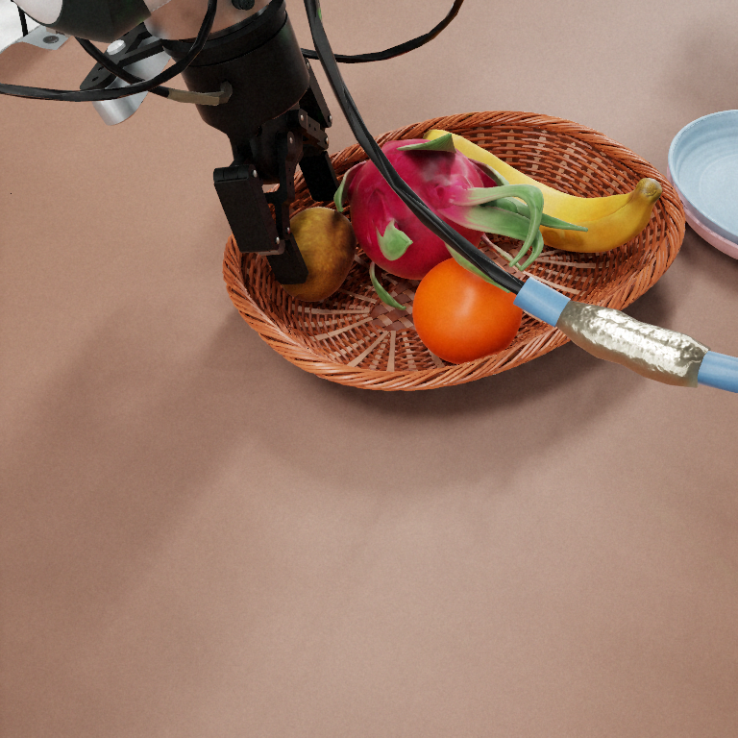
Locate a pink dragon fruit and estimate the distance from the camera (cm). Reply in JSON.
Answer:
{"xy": [461, 200], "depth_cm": 65.9}

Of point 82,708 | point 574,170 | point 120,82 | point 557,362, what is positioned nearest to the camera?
point 82,708

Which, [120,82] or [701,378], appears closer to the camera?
[701,378]

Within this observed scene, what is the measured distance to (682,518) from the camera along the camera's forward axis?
24.93 inches

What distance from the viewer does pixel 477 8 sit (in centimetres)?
109.2

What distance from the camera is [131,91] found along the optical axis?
1.621 feet

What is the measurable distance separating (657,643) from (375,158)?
1.187 feet

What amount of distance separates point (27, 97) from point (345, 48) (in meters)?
0.591

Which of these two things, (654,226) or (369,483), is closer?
(369,483)

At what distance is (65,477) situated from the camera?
0.645 m

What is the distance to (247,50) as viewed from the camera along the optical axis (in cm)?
59.5

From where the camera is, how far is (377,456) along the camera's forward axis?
66.2cm

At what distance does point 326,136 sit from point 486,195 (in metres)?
0.147

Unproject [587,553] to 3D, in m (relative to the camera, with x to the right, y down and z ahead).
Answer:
(0.132, 0.112, 0.614)

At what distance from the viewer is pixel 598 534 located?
623mm

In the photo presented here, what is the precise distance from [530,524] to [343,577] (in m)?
0.122

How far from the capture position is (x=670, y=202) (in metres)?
0.758

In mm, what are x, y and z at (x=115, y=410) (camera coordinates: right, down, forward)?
(-171, 28, 684)
